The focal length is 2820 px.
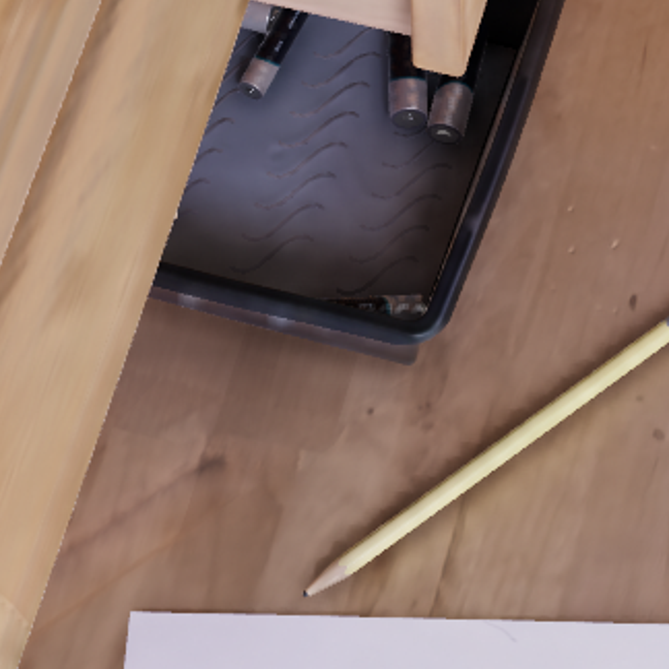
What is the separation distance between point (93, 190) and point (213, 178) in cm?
43.2

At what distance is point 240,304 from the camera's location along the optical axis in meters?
0.961

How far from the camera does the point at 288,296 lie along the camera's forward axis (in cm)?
95.7

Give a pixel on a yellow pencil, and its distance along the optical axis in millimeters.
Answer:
(440,490), 968 millimeters

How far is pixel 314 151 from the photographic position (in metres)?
1.042

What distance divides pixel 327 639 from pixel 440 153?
196 millimetres

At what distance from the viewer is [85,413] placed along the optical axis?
0.592 m

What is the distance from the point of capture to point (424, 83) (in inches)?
40.95

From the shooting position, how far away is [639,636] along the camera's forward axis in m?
0.944

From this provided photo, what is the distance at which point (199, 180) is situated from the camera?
1038mm

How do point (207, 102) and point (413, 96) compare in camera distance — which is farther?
point (413, 96)

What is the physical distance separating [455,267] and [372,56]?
134 mm

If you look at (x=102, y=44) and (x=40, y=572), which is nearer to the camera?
(x=40, y=572)

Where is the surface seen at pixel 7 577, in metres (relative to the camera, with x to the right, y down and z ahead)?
(-0.066, 0.049, 0.572)

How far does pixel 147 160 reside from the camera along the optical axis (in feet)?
2.023

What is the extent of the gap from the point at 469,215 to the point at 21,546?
41.6cm

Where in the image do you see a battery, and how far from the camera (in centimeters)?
(285, 25), 105.7 centimeters

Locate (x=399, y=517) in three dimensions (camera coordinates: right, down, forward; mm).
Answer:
(22, 62, 964)
